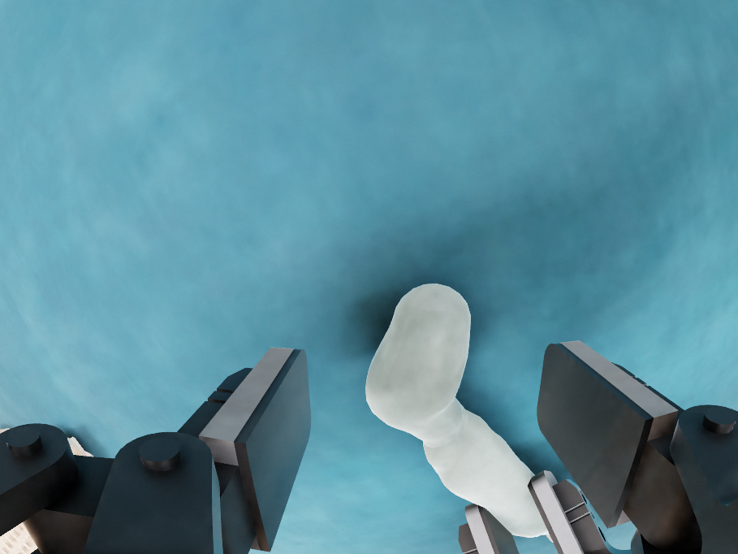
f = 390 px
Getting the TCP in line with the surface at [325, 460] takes 3 centimetres left and 5 centimetres down.
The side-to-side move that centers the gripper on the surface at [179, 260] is 7 centimetres left.
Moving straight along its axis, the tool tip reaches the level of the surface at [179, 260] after 3 centimetres.
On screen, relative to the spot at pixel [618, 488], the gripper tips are higher.
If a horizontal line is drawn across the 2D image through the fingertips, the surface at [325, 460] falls below it.
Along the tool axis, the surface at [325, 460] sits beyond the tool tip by 5 centimetres.
